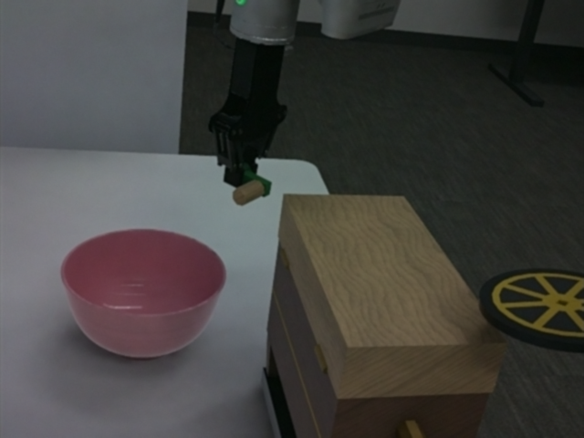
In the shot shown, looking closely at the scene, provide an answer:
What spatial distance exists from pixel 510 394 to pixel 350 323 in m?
1.58

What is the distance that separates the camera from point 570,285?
481 millimetres

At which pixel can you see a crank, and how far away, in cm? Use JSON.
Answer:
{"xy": [262, 188], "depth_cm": 72.6}

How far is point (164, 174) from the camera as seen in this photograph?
1080mm

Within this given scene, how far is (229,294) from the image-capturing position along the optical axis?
2.748 ft

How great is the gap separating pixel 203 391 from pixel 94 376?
0.326ft

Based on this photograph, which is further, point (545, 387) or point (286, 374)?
point (545, 387)

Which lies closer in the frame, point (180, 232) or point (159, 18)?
point (180, 232)

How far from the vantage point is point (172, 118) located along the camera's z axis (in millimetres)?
1154

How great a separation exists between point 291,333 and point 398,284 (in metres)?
0.11

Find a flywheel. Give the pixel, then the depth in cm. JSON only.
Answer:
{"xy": [530, 309], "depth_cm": 45.2}

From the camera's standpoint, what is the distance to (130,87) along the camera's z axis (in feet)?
3.67

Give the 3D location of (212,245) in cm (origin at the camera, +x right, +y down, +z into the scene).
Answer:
(-9.5, 3.2, 92.4)

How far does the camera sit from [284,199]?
62.1cm

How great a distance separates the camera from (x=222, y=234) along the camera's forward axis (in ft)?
3.12

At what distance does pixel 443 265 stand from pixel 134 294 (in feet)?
1.15

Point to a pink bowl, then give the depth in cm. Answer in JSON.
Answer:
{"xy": [137, 281], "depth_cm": 78.0}

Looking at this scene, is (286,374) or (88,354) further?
(88,354)

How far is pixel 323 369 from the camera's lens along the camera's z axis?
49.3cm

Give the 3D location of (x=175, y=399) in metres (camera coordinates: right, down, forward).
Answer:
(-0.102, 0.159, 0.682)
